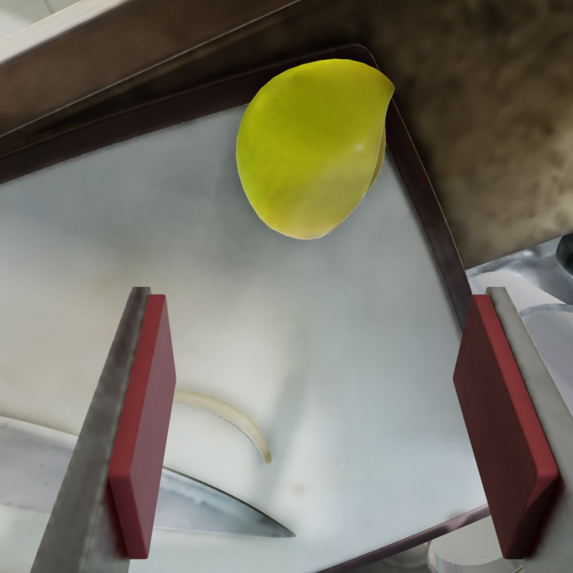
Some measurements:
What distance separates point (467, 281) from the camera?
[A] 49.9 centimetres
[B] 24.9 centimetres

B

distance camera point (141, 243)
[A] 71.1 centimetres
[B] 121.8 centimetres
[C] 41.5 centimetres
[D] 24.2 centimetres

D

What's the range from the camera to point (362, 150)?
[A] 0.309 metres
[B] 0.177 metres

B

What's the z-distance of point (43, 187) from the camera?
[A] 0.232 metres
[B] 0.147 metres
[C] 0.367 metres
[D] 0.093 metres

A

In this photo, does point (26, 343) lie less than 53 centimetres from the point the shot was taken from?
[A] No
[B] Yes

B

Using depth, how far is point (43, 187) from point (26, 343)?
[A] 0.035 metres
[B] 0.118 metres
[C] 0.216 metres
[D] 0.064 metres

D

